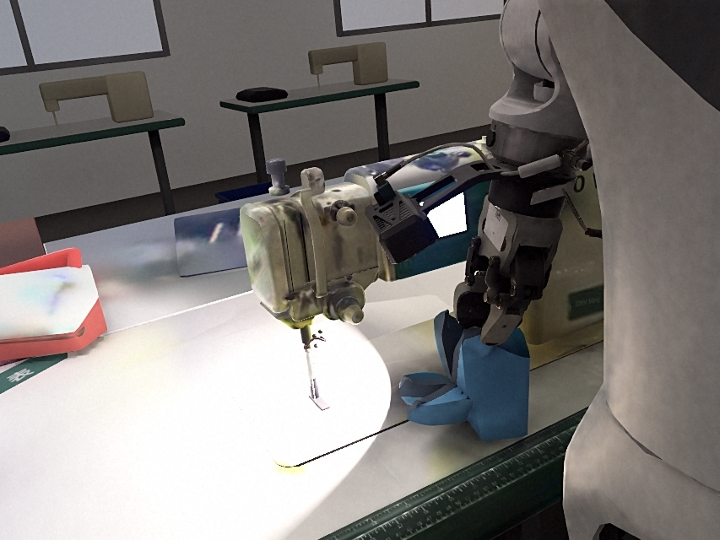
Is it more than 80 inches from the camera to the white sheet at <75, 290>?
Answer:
No.
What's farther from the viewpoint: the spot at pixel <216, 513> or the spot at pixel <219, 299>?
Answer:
Measured from the camera, the farther of the spot at pixel <216, 513> and the spot at pixel <219, 299> is the spot at pixel <219, 299>.
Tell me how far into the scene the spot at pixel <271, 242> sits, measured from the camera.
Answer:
The camera is separated from the spot at pixel <271, 242> by 21.5 inches.
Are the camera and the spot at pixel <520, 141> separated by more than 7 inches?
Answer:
Yes.
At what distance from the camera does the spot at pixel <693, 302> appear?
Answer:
The spot at pixel <693, 302> sits 8.1 inches from the camera.
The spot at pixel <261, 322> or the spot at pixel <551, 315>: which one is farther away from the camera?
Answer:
Of the spot at pixel <261, 322> and the spot at pixel <551, 315>, the one with the larger depth is the spot at pixel <261, 322>.
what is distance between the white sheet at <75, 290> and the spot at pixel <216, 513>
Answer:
The distance from the white sheet at <75, 290> to the spot at pixel <216, 513> is 18.1 inches.
